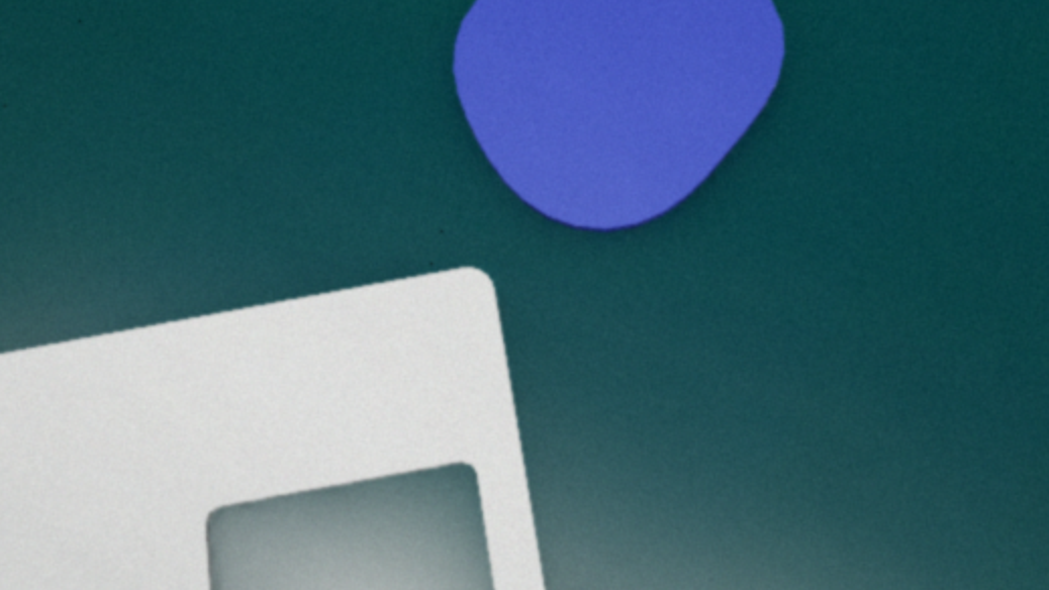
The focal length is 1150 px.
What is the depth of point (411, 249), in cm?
12.7
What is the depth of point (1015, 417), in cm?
11.6
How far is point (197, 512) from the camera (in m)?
0.116
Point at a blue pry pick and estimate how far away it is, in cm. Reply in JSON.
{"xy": [655, 67], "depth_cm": 13.0}
